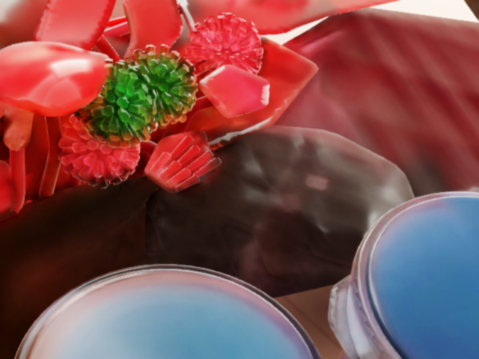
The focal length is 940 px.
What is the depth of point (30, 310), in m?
1.002
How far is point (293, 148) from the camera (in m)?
1.065
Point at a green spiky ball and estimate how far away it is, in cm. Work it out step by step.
Pixel: (125, 99)
Edges: (103, 141), (142, 74)
Size in the image = √((142 − 103)² + (141 − 74)²) = 78 px
True size ≈ 6.8 cm
Distance from the camera = focal length × true size ÷ size in the image = 940 × 6.8 ÷ 78 = 81.9 cm
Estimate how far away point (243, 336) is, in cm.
77.4
